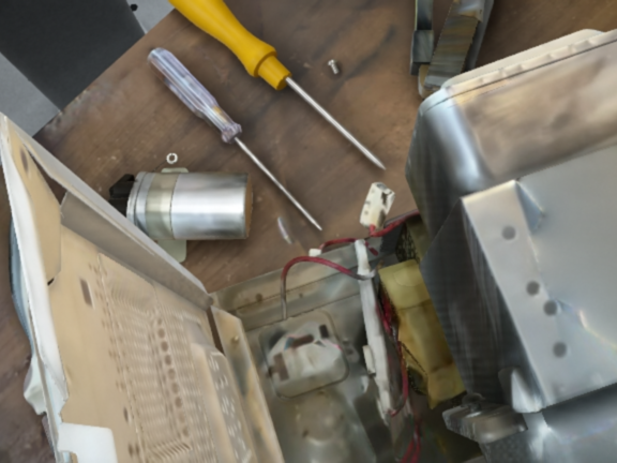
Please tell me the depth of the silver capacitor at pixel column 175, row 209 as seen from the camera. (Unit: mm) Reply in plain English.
Close to 406 millimetres.

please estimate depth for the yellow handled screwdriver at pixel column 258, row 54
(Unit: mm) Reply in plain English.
Somewhere near 451 millimetres.

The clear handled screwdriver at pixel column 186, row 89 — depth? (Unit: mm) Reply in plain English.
It's about 456 millimetres away.

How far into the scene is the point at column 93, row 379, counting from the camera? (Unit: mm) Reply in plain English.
It's about 183 millimetres away.

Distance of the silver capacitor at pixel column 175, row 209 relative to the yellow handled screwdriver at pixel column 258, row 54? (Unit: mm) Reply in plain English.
It's about 127 millimetres.

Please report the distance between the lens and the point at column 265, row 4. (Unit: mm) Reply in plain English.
It's 488 millimetres away.

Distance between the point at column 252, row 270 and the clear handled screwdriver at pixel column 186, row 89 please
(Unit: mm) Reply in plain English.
Just about 134 millimetres.

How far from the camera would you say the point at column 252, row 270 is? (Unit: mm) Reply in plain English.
About 441 millimetres.

